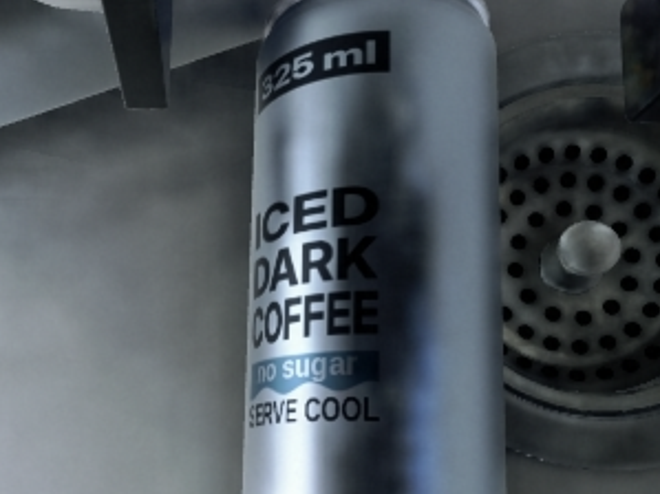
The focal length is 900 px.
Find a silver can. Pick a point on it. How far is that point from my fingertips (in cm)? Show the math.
Where the fingertips would meet: at (386, 87), depth ~ 16.2 cm
Silver can: at (365, 186), depth ~ 18.3 cm
Forward = object depth - fingertip depth = 18.3 - 16.2 = 2.1 cm
Right of the fingertips ~ 0.0 cm
Down from the fingertips ~ 1.4 cm
Straight-line distance = sqrt(forward**2 + right**2 + down**2) = sqrt(2.1**2 + 0.0**2 + 1.4**2) = 2.5 cm
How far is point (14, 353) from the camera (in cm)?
24.2
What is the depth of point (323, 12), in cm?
19.5
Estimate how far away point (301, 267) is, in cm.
18.6
